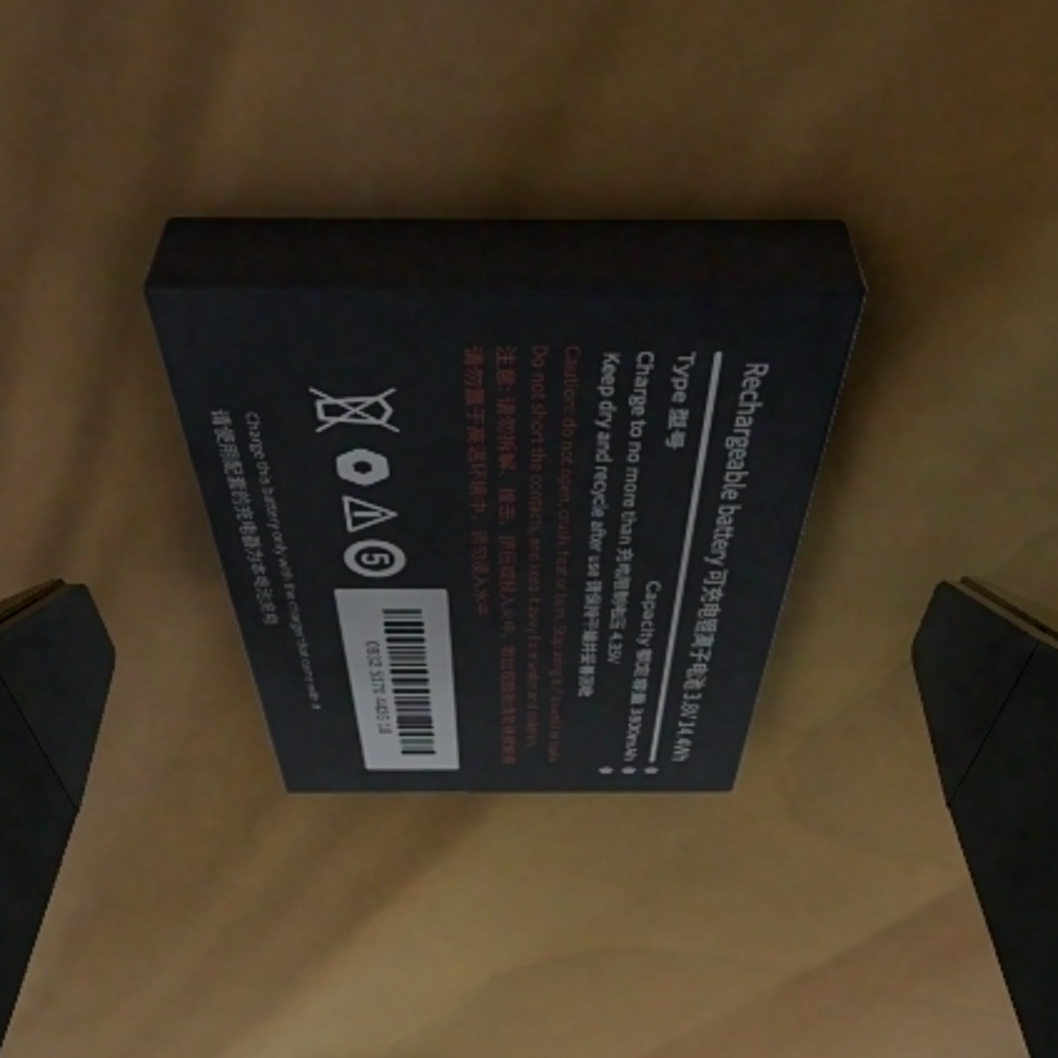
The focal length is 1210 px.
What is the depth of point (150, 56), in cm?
7.8
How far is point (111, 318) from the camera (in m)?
0.09
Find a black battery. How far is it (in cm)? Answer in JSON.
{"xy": [407, 455], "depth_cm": 9.3}
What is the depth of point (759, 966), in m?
0.19
